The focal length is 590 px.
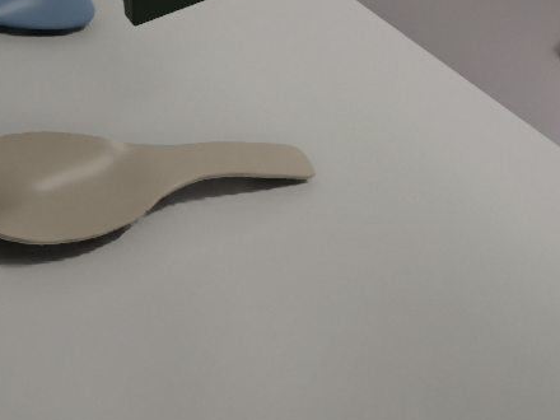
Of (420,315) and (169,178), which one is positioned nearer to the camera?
(169,178)

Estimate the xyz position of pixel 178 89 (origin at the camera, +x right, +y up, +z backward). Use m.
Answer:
(-0.042, 0.050, -0.249)

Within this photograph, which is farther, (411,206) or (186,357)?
(411,206)

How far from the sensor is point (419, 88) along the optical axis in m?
0.430

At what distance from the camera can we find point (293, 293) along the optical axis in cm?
20.1

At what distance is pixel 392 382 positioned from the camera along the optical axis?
0.198m

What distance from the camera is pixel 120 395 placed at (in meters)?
0.141

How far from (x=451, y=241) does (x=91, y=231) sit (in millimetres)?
190

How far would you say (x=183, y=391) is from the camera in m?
0.151

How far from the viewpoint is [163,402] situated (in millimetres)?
146

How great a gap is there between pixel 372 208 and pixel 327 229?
0.041 meters

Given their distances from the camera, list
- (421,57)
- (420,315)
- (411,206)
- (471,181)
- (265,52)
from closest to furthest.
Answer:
1. (420,315)
2. (411,206)
3. (265,52)
4. (471,181)
5. (421,57)

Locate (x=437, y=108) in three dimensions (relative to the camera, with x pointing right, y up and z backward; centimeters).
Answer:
(11.1, 7.2, -42.1)

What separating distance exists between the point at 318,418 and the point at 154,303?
5.7 cm

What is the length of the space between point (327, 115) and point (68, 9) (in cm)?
13.9

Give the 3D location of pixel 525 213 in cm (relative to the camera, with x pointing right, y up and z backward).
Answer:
(15.4, -0.2, -37.5)

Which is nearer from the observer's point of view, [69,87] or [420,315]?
[69,87]

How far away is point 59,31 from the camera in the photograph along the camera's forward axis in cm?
23.0

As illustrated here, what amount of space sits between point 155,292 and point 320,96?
0.613 ft

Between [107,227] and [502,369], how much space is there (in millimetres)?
168

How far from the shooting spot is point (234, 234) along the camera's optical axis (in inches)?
8.06

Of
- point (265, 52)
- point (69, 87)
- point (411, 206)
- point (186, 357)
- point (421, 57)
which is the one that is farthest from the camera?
point (421, 57)

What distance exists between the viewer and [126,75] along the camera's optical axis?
23.5 cm
